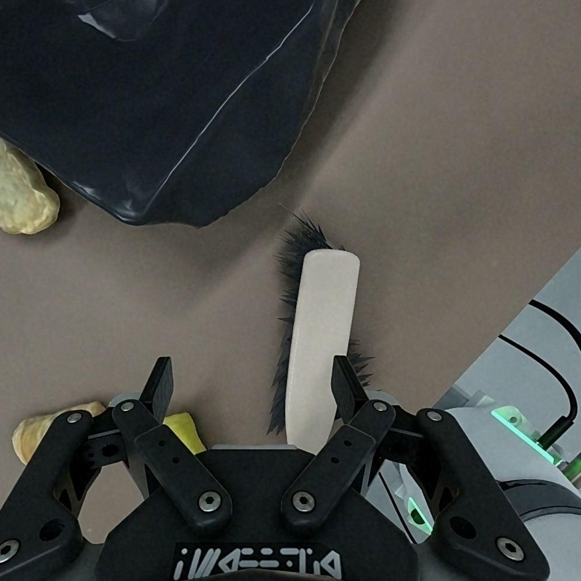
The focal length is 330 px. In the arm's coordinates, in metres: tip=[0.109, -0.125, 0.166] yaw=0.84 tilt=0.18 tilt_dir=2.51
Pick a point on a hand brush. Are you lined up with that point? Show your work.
Hand brush: at (329, 306)
Going straight down, the gripper lands at: (252, 317)
Offset right in the image ~ 0.051 m
Offset up in the image ~ 0.021 m
Image right, in the arm's axes = (cos(yaw), sin(yaw)) = (cos(0.84), sin(0.84)) = (0.667, 0.745)
Image up, in the arm's axes = (-sin(yaw), cos(yaw)) = (-0.745, 0.667)
Move = offset right * image right + offset up * image up = 0.051 * (0.667, 0.745) + 0.021 * (-0.745, 0.667) = (0.018, 0.052) m
Goal = tip + move = (0.109, -0.125) + (0.018, 0.052) = (0.127, -0.073) m
Distance to move = sqrt(0.018**2 + 0.052**2) = 0.055 m
Lined up (within 0.02 m)? 0.055 >= 0.02, so no
